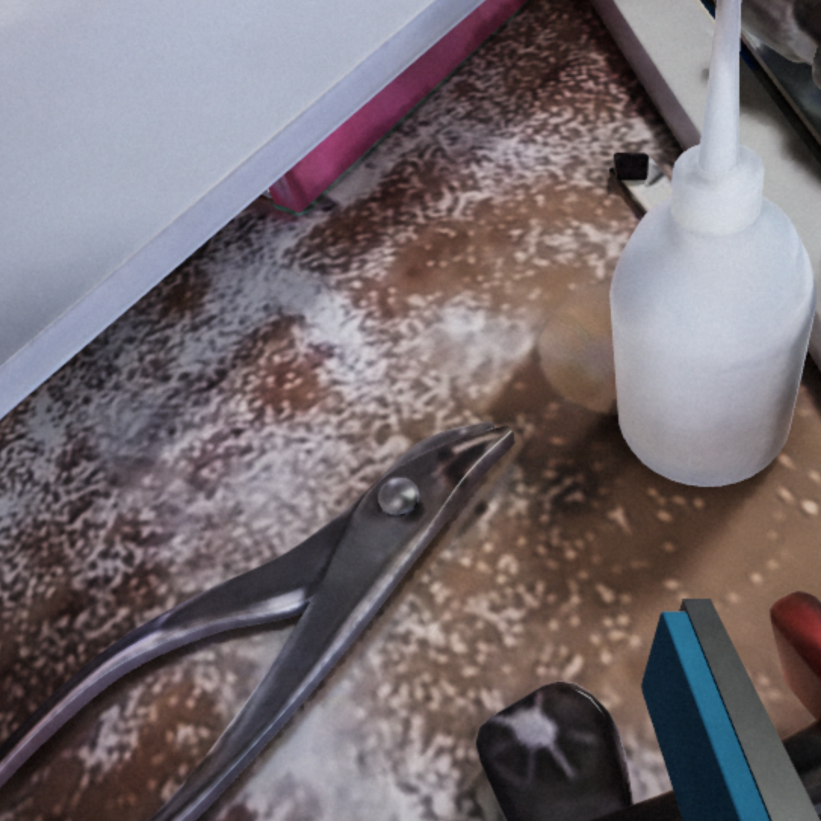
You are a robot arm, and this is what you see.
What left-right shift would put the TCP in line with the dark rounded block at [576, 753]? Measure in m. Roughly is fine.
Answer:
right 0.06 meters
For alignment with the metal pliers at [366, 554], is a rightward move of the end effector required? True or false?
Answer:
true
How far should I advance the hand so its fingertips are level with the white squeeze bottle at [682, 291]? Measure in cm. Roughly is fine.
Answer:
11 centimeters
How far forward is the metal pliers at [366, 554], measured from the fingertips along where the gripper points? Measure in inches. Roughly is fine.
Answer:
5 inches
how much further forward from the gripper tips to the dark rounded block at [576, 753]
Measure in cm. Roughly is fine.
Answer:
5 centimeters
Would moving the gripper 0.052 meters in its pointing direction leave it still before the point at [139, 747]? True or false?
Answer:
true
